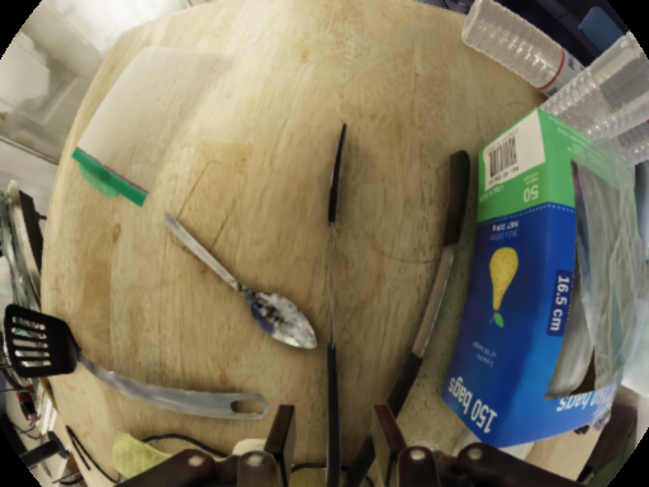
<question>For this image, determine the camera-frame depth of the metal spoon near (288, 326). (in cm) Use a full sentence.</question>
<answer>The distance from the camera to the metal spoon near (288, 326) is 16.5 cm.</answer>
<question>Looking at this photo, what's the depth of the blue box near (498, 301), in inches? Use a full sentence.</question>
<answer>In camera coordinates, the blue box near (498, 301) has a depth of 4.9 in.</answer>
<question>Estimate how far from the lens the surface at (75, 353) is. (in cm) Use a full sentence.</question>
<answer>The surface at (75, 353) has a depth from the camera of 16.0 cm.</answer>
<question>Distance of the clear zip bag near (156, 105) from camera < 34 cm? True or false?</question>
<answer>true</answer>
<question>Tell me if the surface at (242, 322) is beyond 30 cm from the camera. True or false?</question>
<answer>false</answer>
